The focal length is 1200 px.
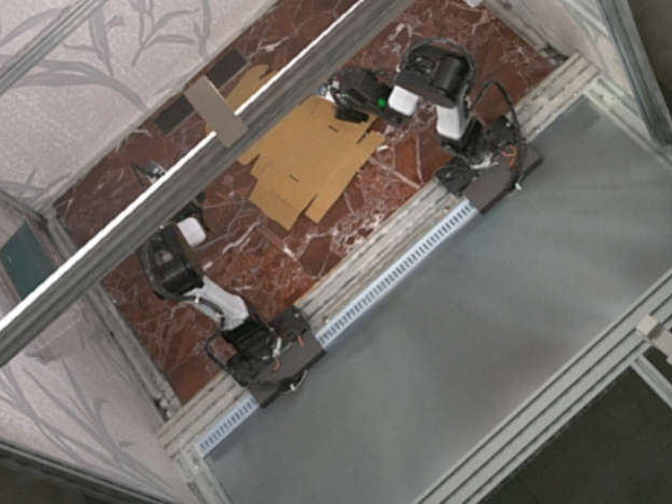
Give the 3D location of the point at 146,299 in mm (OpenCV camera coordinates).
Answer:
(-437, 108, 2818)

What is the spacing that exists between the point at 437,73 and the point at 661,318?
2.100 feet

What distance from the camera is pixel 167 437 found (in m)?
2.655

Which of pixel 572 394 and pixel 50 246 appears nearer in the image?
pixel 572 394

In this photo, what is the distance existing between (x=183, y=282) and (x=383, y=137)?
66.2cm

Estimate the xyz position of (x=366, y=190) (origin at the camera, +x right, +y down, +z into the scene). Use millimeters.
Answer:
(68, -136, 2682)

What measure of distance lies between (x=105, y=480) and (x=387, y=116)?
90.2cm

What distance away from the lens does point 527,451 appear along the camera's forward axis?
7.587ft

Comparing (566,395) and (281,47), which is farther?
(281,47)

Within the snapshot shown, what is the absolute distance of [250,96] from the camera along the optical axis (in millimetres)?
2907

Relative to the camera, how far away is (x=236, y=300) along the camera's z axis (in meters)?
2.472

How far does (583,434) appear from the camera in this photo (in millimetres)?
3057

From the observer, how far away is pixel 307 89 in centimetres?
172.9

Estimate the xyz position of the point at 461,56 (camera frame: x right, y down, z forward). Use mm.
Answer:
(232, -362, 2212)

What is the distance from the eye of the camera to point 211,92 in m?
1.737

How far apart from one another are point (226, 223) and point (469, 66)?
2.684ft

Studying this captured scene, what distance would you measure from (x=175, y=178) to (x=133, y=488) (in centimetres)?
74.1

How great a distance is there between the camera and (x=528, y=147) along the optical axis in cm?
253.2

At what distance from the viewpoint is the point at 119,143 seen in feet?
9.956

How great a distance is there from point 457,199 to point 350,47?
3.071 feet

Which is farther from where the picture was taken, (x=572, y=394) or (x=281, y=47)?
(x=281, y=47)
